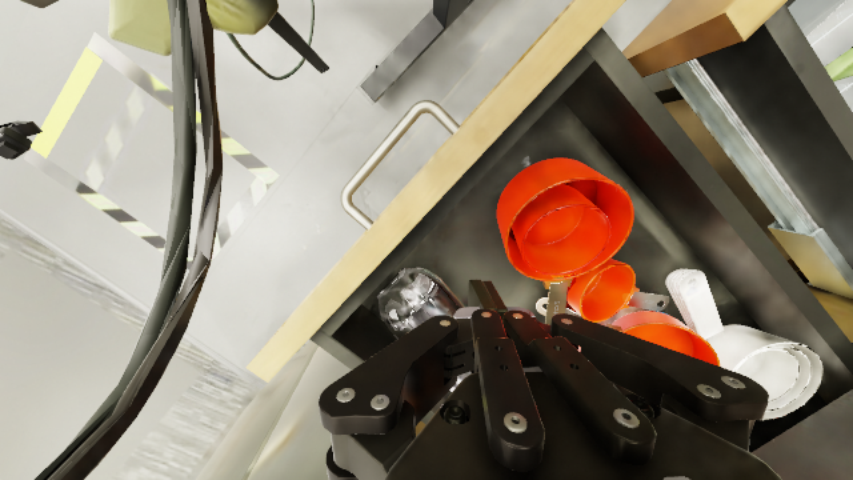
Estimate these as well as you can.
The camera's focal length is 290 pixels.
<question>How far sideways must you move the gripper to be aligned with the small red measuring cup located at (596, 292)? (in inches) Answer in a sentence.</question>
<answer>Taken left-right from the claw, the small red measuring cup located at (596, 292) is located 5.2 inches right.</answer>
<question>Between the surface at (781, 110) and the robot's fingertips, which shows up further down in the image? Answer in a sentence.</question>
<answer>The robot's fingertips are further down in the image.</answer>
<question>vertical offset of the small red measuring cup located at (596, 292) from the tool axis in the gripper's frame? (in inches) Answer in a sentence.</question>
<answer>The up/down move of the end effector in its own frame that lines it up with the small red measuring cup located at (596, 292) is 1.7 inches down.</answer>
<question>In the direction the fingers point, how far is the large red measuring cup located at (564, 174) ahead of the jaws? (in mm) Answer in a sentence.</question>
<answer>Ignoring sideways offset, the large red measuring cup located at (564, 174) is ahead of the fingertips along the gripper's pointing direction by 42 millimeters.</answer>
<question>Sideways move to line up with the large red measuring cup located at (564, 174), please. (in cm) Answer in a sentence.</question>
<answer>The TCP must translate sideways to align with the large red measuring cup located at (564, 174), by 6.2 centimeters right.</answer>
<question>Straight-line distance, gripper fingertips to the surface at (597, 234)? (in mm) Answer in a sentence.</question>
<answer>The straight-line distance between the gripper tips and the surface at (597, 234) is 123 millimeters.</answer>
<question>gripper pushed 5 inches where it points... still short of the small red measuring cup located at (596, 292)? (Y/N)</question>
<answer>N</answer>
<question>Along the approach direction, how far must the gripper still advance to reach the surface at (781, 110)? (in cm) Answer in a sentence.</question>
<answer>Measured along the approach axis, the fingertips are short of the surface at (781, 110) by 5.3 centimeters.</answer>
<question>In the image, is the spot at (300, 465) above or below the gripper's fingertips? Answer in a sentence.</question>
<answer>The spot at (300, 465) appears below the gripper's fingertips in the image.</answer>
